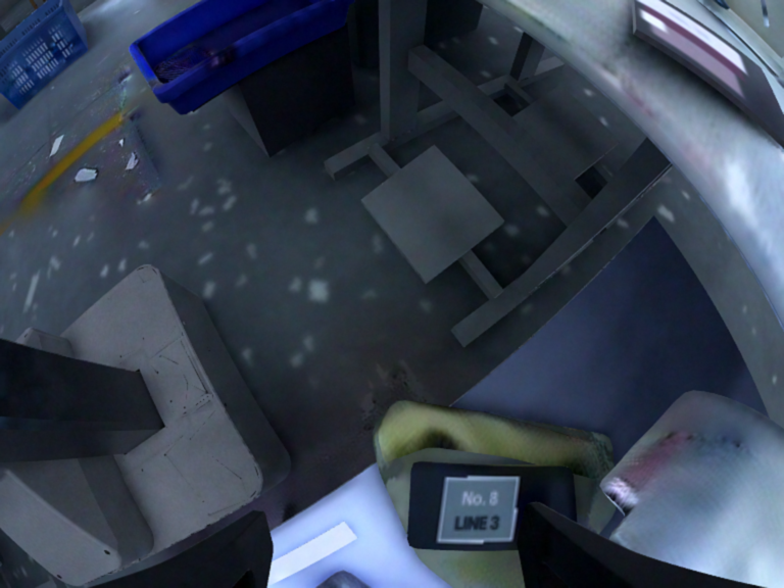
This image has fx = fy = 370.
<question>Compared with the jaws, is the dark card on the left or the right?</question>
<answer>right</answer>
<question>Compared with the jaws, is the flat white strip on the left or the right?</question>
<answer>left</answer>
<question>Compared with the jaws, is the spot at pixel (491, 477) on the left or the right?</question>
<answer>right</answer>
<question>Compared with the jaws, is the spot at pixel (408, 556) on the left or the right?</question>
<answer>right</answer>
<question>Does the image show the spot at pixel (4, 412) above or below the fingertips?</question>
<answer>above</answer>
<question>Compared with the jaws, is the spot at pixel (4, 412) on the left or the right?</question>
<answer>left</answer>
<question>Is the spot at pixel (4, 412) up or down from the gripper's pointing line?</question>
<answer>down</answer>
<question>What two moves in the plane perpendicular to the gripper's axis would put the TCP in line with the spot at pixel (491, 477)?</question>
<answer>right: 8.1 cm; down: 12.8 cm</answer>
